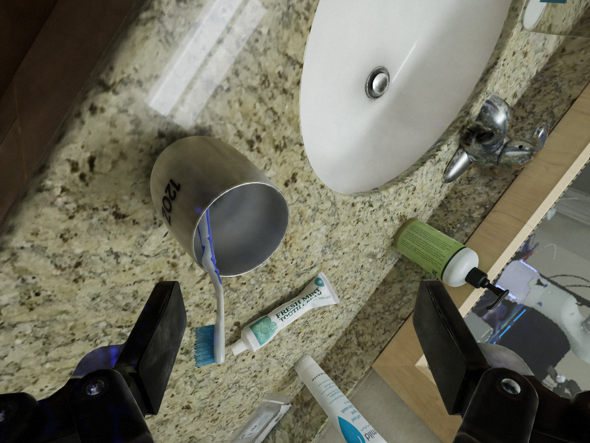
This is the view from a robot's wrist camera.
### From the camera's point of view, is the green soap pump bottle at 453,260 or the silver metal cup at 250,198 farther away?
The green soap pump bottle.

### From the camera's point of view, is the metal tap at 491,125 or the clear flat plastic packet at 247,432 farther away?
The clear flat plastic packet.

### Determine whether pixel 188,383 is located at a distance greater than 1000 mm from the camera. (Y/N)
N.

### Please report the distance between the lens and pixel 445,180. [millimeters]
598 mm.

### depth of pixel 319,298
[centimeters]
50.8 cm.

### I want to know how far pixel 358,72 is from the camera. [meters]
0.583 m.

